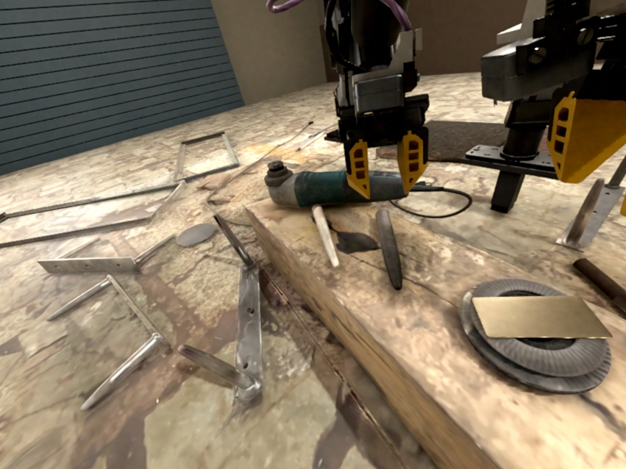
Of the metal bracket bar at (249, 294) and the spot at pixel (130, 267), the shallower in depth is the metal bracket bar at (249, 294).
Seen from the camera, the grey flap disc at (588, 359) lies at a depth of 16.1 cm.
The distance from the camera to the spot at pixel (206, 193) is 105.7 cm.
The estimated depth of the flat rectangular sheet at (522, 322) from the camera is 19.0 cm.
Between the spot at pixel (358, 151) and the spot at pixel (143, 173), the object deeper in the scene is the spot at pixel (143, 173).
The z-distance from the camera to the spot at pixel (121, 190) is 131.7 cm.
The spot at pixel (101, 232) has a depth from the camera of 94.5 cm.
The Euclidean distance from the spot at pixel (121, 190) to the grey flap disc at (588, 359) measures 166.5 cm.
